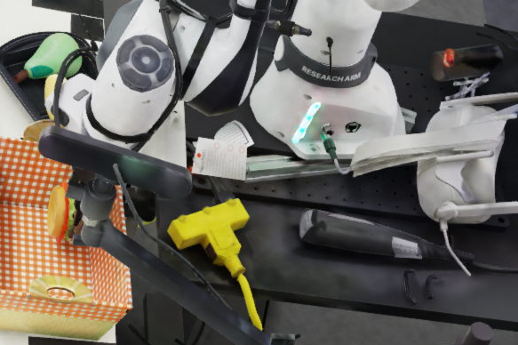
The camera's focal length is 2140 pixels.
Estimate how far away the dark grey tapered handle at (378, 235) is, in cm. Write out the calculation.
Physical span ≈ 4.0 cm
Edges: (375, 254), (380, 225)
Apparent span = √((380 - 375)² + (254 - 225)²) = 29 px
Depth = focal length × physical span / apparent span = 2140 × 4.0 / 29 = 295.2 cm
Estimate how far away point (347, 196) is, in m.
2.940
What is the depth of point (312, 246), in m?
2.876
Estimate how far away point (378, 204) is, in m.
2.948
